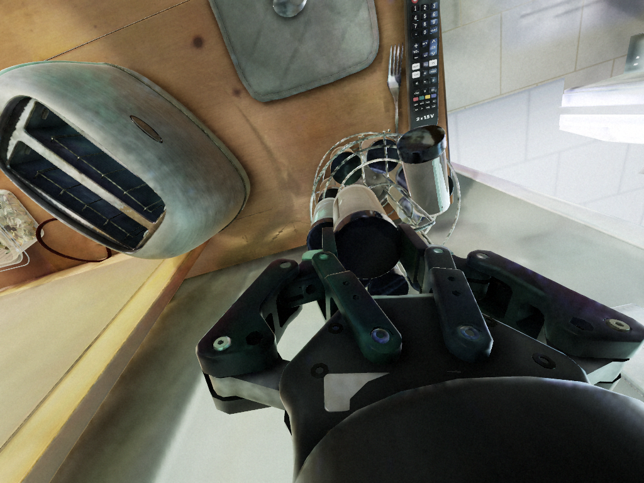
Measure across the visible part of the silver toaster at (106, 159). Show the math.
Actual span ≈ 21.7 cm
Edges: (60, 221), (160, 87)
Span in pixels = sqrt((160 - 60)^2 + (221 - 87)^2) = 167 px
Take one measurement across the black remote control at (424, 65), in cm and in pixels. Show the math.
Actual span ≈ 4.6 cm
Edges: (405, 65), (438, 65)
Span in pixels = 438 - 405 = 33 px
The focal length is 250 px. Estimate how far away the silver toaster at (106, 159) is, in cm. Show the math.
Depth = focal length * actual span / span in pixels = 250 * 21.7 / 167 = 32.5 cm
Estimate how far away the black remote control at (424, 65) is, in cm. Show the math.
Depth = focal length * actual span / span in pixels = 250 * 4.6 / 33 = 34.8 cm
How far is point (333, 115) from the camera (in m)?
0.415
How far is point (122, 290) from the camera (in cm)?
36.9
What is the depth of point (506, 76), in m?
1.142
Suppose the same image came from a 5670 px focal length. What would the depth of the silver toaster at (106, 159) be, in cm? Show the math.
Depth = focal length * actual span / span in pixels = 5670 * 21.7 / 167 = 736.8 cm
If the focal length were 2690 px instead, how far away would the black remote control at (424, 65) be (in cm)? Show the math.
Depth = focal length * actual span / span in pixels = 2690 * 4.6 / 33 = 375.0 cm
